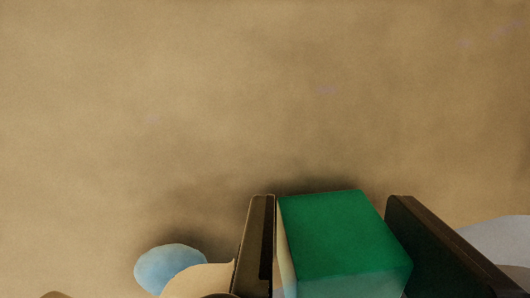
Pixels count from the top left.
In this camera frame, is the point at (219, 242) above or below where the gripper is pointing, i.e. should it move up or down? down
What's the remaining forward stroke to the point at (407, 189)? A rough figure will do. roughly 1 cm
Do I correct left or right to get aligned with the point at (407, 189)? right
